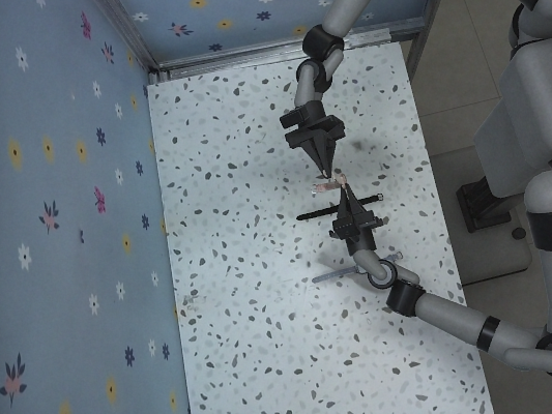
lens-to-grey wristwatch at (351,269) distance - 127 cm
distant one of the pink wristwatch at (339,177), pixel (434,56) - pixel (434,56)
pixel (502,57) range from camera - 215 cm
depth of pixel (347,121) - 136 cm
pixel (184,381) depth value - 124 cm
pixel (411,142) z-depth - 133 cm
